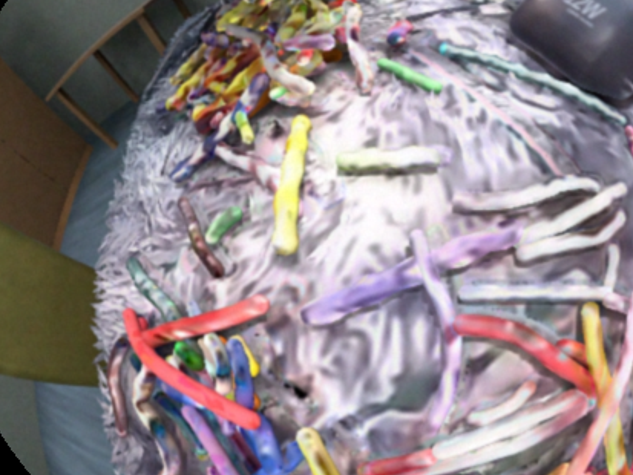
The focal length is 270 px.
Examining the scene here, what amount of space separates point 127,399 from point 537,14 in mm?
297

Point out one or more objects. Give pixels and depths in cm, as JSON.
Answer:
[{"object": "red pipe cleaner", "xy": [219, 408], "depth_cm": 6.7}, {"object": "dark grey rounded box", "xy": [586, 55], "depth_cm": 6.5}]

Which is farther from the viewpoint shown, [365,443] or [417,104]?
[417,104]

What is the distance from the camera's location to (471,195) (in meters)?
0.080

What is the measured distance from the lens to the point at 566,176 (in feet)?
0.225

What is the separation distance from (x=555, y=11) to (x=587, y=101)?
0.195 feet

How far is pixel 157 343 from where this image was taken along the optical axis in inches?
3.31

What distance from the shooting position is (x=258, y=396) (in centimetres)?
8.1

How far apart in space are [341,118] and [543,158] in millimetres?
92

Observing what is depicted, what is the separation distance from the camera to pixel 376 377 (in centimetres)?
7.4

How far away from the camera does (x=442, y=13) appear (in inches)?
5.16

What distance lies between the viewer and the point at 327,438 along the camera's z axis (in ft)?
0.229

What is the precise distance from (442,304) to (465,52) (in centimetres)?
13.1

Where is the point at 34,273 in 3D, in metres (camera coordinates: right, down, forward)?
(-0.279, 0.041, 0.166)

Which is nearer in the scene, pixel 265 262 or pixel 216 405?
pixel 216 405

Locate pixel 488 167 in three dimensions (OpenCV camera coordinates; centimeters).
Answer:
(6.5, -2.6, 8.7)

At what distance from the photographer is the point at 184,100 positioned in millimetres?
148

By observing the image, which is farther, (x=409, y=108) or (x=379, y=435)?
(x=409, y=108)
